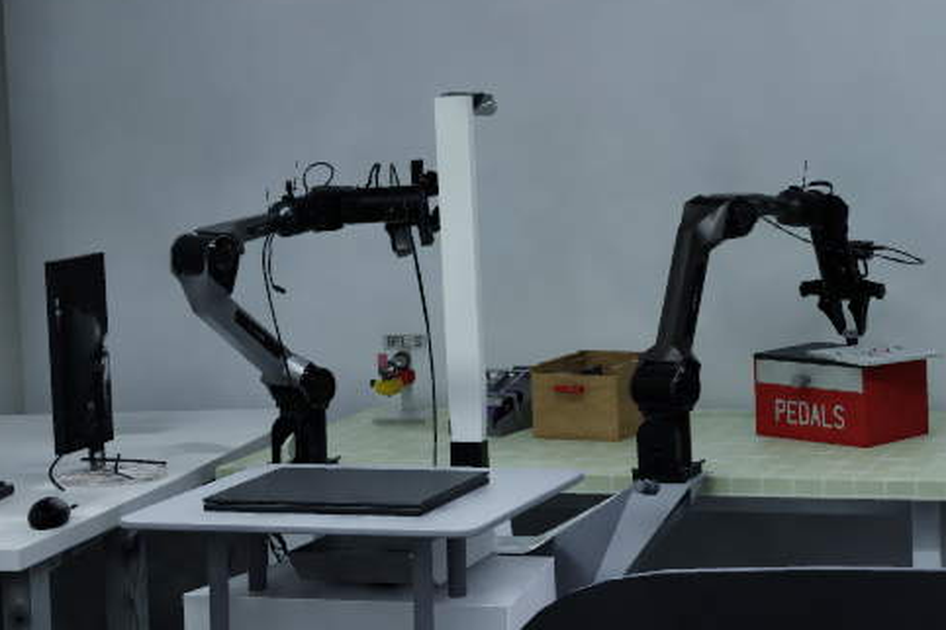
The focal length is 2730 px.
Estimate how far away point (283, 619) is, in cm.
371.7
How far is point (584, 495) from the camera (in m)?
4.244
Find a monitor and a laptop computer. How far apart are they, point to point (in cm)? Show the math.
Monitor: pixel (87, 335), depth ≈ 427.7 cm
Laptop computer: pixel (404, 488), depth ≈ 366.5 cm
Difference in the image plane ≈ 59.4 cm
Depth difference = 427.7 − 366.5 = 61.2 cm
Total distance = √(difference in the image plane² + depth difference²) = √(59.4² + 61.2²) = 85.3 cm
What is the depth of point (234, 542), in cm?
502.3
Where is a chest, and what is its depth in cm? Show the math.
Location: (817, 402)
Opposite edges: (754, 395), (927, 395)
Span in the image = 927 − 754 = 173 px
Actual span ≈ 28.3 cm
Distance = focal length × actual span ÷ span in the image = 2730 × 28.3 ÷ 173 = 446.6 cm
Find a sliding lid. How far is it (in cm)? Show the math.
Location: (876, 357)
Opposite edges: (806, 354), (942, 354)
Span in the image = 942 − 806 = 136 px
Actual span ≈ 22.1 cm
Distance = focal length × actual span ÷ span in the image = 2730 × 22.1 ÷ 136 = 443.6 cm
